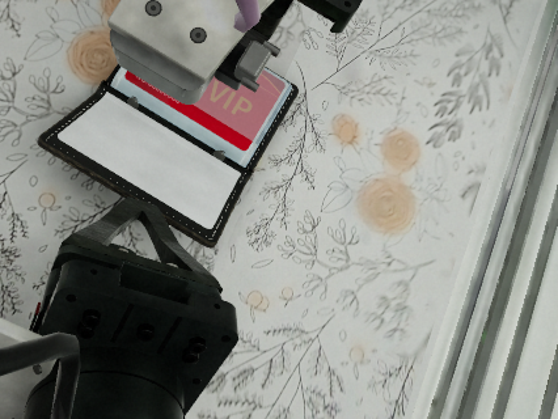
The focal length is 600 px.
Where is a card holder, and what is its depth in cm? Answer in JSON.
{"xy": [170, 176], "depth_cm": 33.1}
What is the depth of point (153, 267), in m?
0.231
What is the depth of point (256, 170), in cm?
37.3
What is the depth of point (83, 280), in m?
0.193
